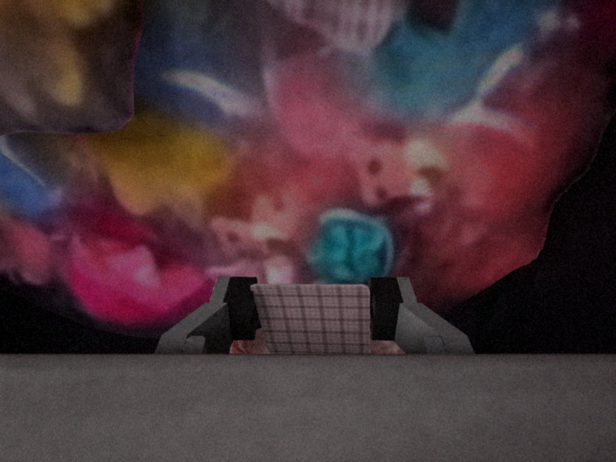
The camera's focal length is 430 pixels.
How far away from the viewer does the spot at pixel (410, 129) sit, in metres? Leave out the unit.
0.177
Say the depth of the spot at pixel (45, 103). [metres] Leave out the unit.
0.157
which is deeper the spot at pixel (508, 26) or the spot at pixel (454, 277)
spot at pixel (454, 277)
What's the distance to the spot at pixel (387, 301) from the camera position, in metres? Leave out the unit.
0.146
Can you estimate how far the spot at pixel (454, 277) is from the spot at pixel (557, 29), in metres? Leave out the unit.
0.147
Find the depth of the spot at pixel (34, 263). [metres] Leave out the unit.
0.274
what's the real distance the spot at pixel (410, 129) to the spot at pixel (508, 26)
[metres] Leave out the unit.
0.051
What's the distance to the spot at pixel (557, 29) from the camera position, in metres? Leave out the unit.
0.143
